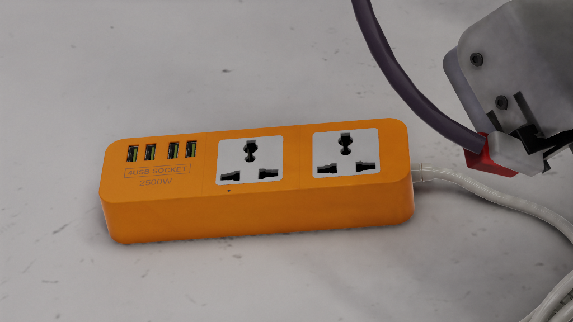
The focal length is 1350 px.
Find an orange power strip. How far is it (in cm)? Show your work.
Pixel: (292, 178)
Endpoints: (98, 193), (432, 168)
Apparent span = √((432 - 98)² + (193 - 168)²) = 335 px
True span ≈ 17.4 cm
Depth = focal length × true span / apparent span = 1350 × 17.4 / 335 = 70.1 cm
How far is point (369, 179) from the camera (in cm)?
68.4
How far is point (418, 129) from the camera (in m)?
0.753
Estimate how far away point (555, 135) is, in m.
0.515
